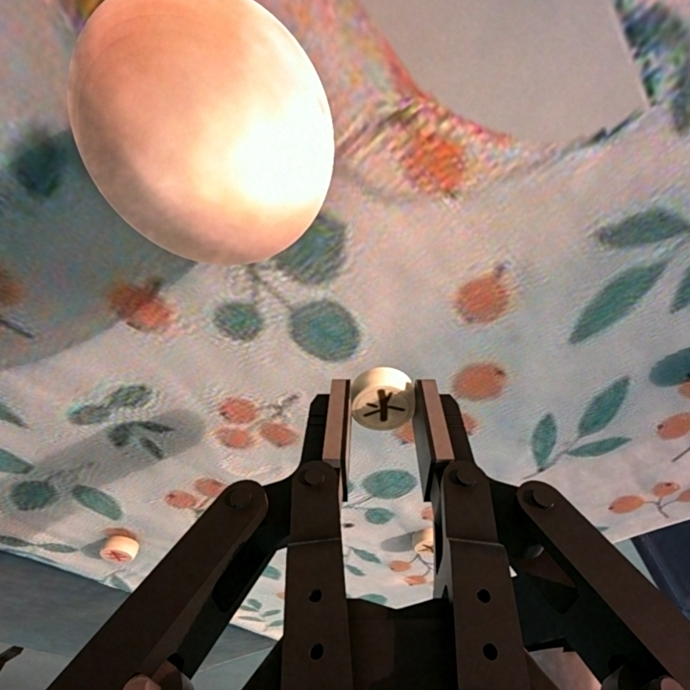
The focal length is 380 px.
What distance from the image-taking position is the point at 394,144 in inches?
5.14

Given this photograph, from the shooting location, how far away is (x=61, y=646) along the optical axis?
0.461m

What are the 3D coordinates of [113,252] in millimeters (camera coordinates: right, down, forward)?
(-92, -36, 158)

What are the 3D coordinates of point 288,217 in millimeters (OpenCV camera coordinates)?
(-14, -31, 96)

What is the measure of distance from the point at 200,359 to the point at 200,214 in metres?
0.114

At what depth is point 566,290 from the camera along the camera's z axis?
6.22 inches

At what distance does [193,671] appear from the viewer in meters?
0.085

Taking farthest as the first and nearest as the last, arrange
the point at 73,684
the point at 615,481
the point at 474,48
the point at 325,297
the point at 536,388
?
the point at 615,481 > the point at 536,388 > the point at 325,297 > the point at 474,48 > the point at 73,684

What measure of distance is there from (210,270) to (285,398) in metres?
0.076

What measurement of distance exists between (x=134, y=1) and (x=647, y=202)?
16.3 centimetres

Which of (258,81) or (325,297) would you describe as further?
(325,297)

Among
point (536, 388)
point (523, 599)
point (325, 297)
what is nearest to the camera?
point (325, 297)

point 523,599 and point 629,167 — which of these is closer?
point 629,167

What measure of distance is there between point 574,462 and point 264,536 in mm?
209

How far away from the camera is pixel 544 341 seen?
0.570 ft

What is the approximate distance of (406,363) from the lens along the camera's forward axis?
0.185 metres

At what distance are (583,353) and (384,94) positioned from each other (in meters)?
0.143

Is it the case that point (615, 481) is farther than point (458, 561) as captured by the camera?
Yes

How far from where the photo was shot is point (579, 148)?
12.8 cm

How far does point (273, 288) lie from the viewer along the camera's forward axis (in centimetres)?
16.4

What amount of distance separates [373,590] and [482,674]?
33.0 cm

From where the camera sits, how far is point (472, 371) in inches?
7.34

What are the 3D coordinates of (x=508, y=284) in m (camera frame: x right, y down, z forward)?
(0.070, -0.025, 0.158)
